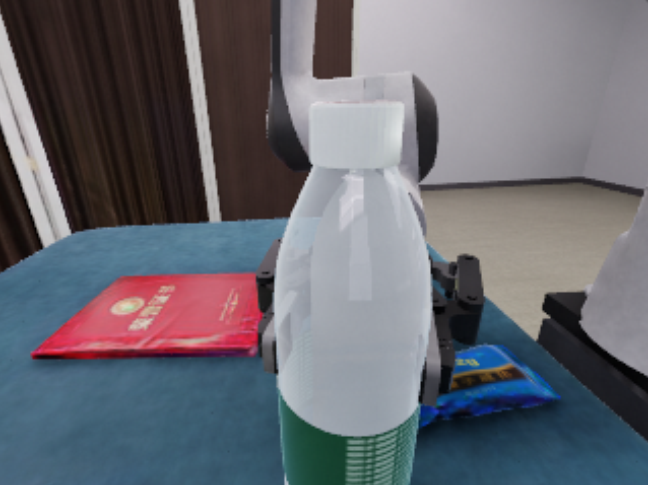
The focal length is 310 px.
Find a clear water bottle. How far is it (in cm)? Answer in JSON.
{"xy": [340, 279], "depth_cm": 9.4}
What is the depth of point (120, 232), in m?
0.641
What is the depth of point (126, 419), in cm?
24.6
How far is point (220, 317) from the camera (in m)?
0.351
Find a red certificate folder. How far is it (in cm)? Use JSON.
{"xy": [232, 317], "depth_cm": 35.0}
